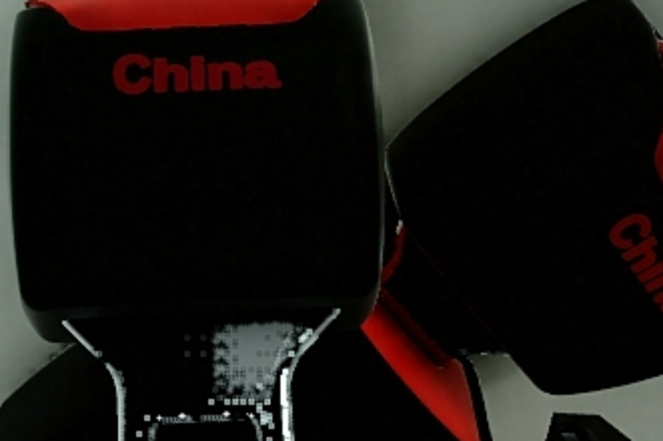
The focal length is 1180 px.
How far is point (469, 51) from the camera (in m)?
0.184
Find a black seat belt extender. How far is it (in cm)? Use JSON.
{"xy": [127, 181], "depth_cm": 14.6}
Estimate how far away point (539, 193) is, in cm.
16.1
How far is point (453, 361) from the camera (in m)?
0.203
